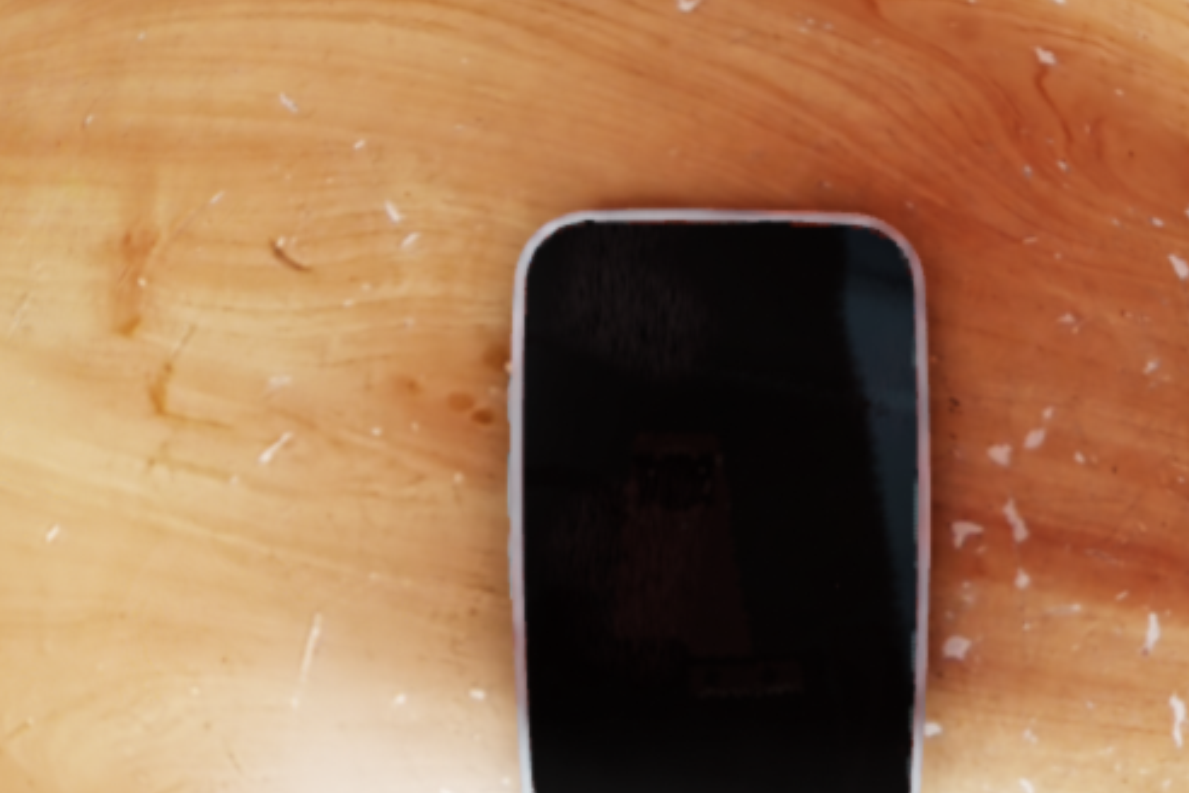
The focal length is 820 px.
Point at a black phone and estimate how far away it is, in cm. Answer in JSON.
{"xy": [665, 506], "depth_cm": 14.2}
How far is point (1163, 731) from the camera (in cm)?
15.8
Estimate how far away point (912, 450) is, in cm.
14.4
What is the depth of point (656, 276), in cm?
14.2
